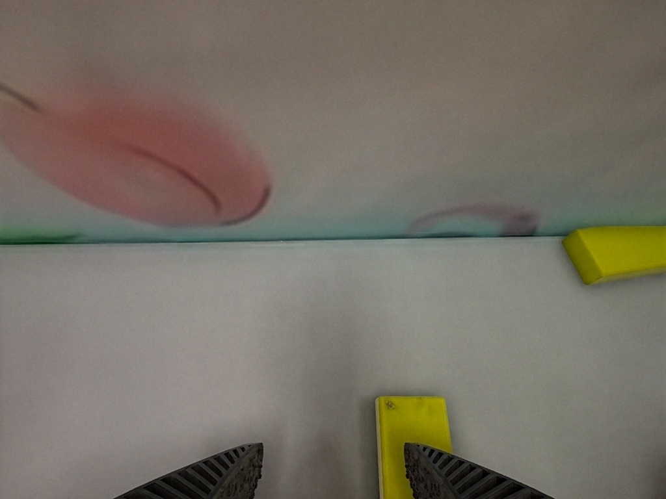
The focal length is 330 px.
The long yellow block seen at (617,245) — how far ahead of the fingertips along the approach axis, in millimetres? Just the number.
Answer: 64
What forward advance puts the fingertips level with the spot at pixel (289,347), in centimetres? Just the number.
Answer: 5.4
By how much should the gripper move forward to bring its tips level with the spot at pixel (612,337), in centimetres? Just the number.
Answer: 5.6
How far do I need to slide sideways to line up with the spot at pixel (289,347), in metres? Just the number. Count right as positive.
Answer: -0.023
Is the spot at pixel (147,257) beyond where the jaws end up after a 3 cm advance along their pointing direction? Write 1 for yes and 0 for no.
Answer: 1
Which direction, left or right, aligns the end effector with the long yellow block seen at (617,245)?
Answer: right
